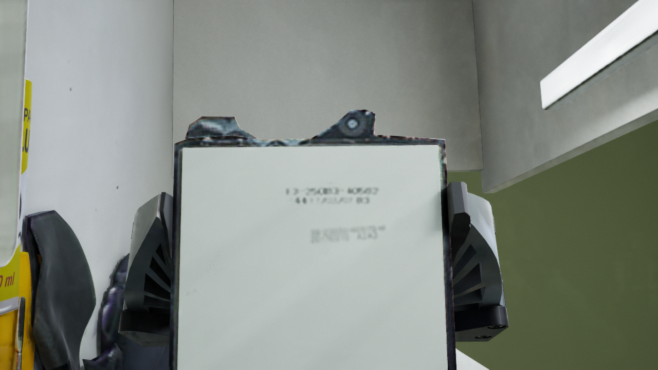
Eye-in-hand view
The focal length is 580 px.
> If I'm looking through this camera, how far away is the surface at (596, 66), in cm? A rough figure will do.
38 cm.
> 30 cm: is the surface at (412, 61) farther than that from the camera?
Yes.
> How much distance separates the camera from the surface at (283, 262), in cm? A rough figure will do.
14 cm.
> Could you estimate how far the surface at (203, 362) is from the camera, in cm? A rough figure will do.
14 cm.
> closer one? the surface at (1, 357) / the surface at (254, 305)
The surface at (254, 305).
